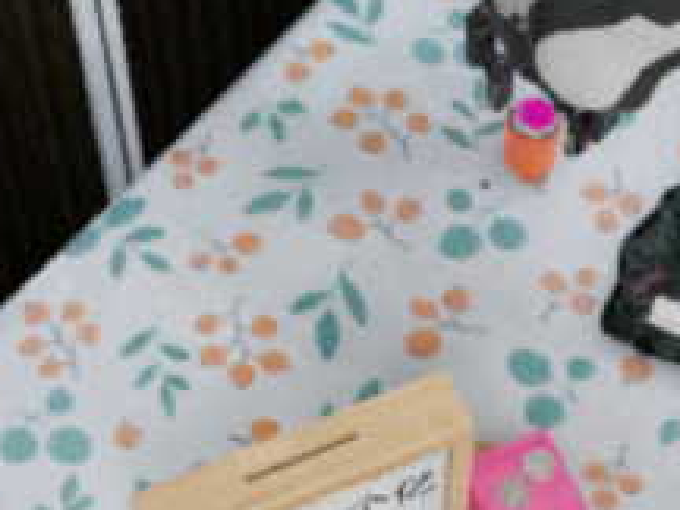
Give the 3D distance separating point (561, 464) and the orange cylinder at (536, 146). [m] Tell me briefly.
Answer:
The segment joining point (561, 464) and the orange cylinder at (536, 146) has a length of 0.30 m.
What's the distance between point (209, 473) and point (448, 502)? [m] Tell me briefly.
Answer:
distance from point (209, 473) to point (448, 502) is roughly 0.19 m
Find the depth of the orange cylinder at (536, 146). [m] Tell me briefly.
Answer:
Measured from the camera, the orange cylinder at (536, 146) is 1.73 m away.
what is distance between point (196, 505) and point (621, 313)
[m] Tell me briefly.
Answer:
The real-world distance between point (196, 505) and point (621, 313) is approximately 0.45 m.
